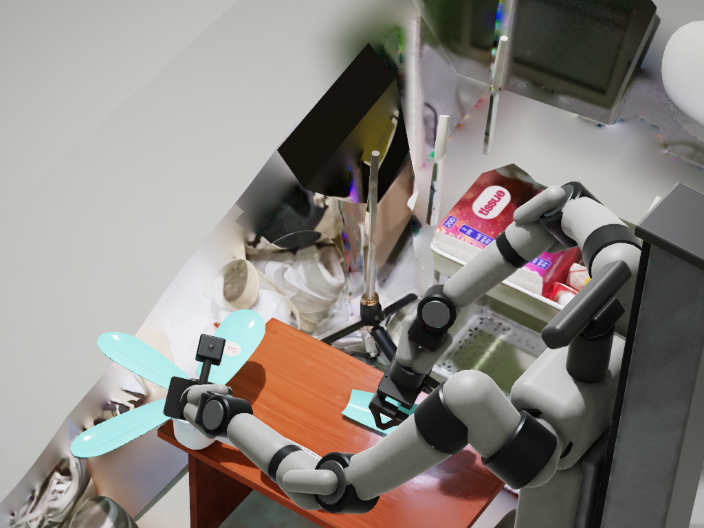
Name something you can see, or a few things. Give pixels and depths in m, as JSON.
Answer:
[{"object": "teal fan blade", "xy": [157, 370], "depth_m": 3.737}, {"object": "black tripod stand", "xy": [377, 312], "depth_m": 4.281}]

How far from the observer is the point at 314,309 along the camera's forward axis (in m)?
4.32

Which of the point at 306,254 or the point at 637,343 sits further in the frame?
the point at 306,254

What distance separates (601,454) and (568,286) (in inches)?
32.25

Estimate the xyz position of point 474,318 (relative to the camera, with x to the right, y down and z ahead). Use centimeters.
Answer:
(24.0, 10.7, 435.0)

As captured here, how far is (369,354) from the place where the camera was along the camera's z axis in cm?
429.0

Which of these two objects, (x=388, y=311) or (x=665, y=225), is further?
(x=388, y=311)

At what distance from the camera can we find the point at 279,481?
129.52 inches

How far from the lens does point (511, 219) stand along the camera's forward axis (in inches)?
157.51

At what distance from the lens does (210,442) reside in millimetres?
3715

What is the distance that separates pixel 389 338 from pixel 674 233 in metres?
1.48

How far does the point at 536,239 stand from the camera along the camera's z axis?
3.48m

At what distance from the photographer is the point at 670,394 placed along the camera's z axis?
2.99 m

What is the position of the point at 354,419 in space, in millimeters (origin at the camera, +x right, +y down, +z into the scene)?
(4, 264, 3777)

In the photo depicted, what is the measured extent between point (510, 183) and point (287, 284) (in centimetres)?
51.3

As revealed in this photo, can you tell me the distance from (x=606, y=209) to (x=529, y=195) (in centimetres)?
70.5

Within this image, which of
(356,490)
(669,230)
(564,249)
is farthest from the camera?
(564,249)

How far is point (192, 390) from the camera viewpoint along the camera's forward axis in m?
3.52
